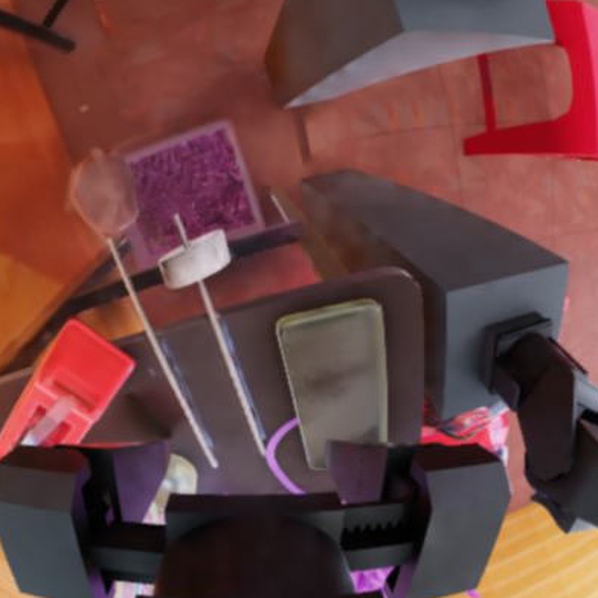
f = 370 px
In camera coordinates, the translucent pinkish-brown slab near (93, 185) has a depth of 68.0 cm.
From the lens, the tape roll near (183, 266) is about 21.9 cm away.
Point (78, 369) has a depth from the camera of 20.4 cm.
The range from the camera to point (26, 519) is 7.5 cm.
